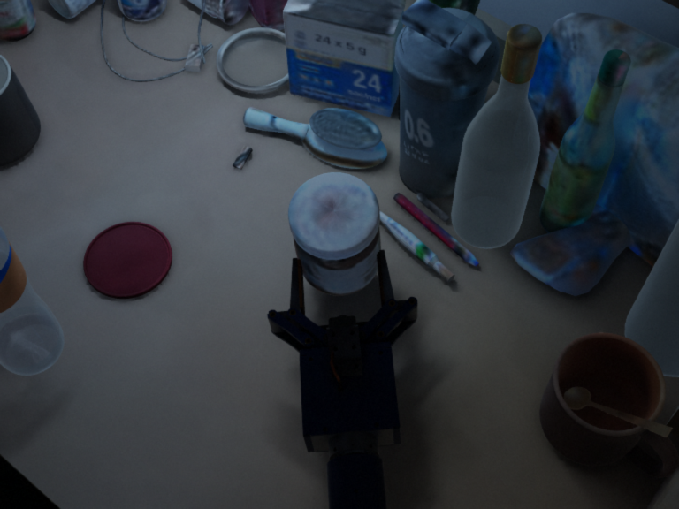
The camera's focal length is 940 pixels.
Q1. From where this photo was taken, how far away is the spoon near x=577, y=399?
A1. Somewhere near 0.879 meters.

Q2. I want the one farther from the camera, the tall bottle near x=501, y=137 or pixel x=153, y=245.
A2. The farther one is pixel x=153, y=245.

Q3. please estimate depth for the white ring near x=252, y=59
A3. About 1.131 meters.

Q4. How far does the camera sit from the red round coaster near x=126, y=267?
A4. The depth is 0.979 meters.

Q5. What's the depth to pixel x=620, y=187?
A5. 0.937 meters, roughly.

